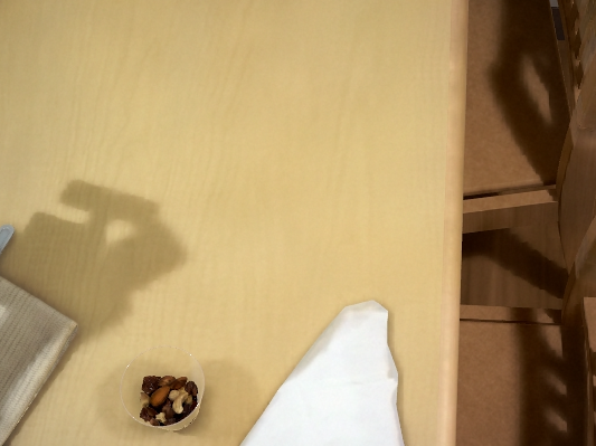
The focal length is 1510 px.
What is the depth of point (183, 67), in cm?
179.3
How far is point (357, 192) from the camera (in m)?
1.69
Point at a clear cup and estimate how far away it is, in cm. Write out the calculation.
Location: (170, 360)
Edge pixels: (122, 378), (203, 394)
Size in pixels = sqrt((203 - 122)**2 + (394 - 378)**2) = 83 px
Physical size ~ 9.0 cm
Depth = focal length * physical size / size in pixels = 1510 * 9.0 / 83 = 163.7 cm
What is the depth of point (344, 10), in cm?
179.7
